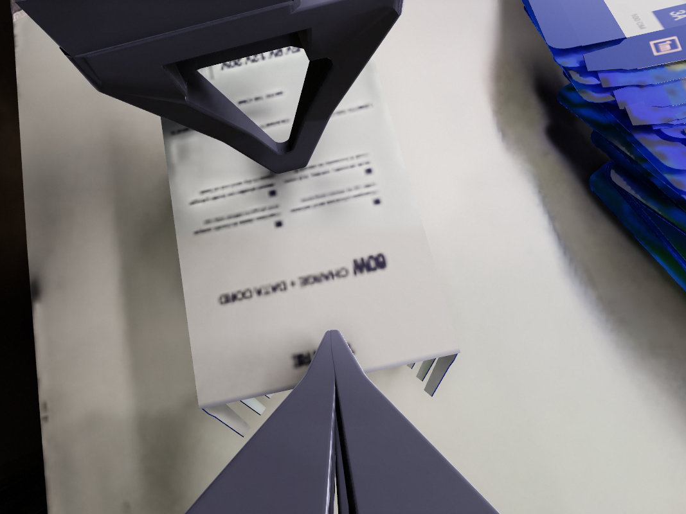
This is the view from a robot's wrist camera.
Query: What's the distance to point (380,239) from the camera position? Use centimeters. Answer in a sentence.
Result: In this image, the depth of point (380,239) is roughly 12.7cm.
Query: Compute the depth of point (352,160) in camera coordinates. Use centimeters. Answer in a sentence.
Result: The distance between the lens and point (352,160) is 13.3cm.
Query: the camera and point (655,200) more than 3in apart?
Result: yep
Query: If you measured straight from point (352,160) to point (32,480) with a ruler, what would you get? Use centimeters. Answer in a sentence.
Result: From point (352,160) to point (32,480) it is 58.6cm.
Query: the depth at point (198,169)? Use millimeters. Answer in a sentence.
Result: The estimated depth of point (198,169) from the camera is 131mm.
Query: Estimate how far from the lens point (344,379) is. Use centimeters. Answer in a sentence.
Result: The z-distance from the camera to point (344,379) is 7.4cm.
